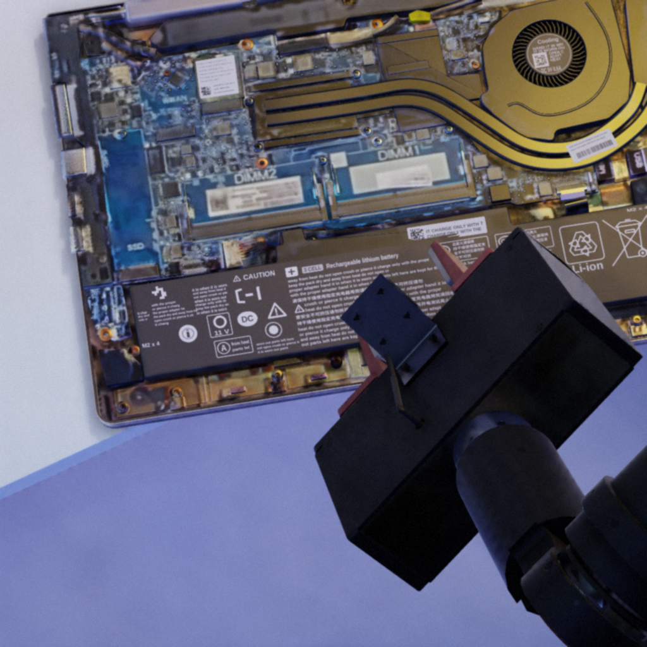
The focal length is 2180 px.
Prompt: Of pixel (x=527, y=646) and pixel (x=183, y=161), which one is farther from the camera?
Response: Pixel (x=527, y=646)

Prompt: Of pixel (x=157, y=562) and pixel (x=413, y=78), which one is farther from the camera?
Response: Pixel (x=157, y=562)

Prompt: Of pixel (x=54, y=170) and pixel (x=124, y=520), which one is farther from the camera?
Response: Pixel (x=124, y=520)

